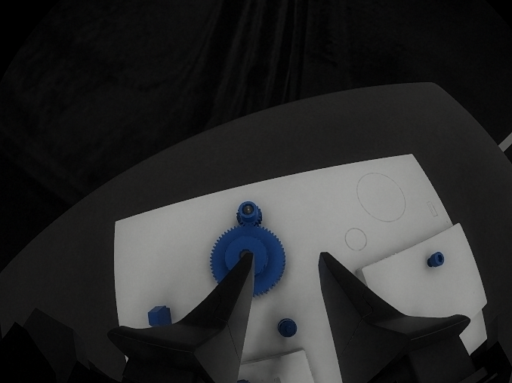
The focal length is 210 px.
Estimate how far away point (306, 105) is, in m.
0.281
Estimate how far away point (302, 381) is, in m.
0.126
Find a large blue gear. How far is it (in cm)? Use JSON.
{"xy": [275, 253], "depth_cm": 17.0}
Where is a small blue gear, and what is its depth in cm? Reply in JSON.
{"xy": [246, 219], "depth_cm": 17.4}
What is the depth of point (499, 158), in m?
0.264
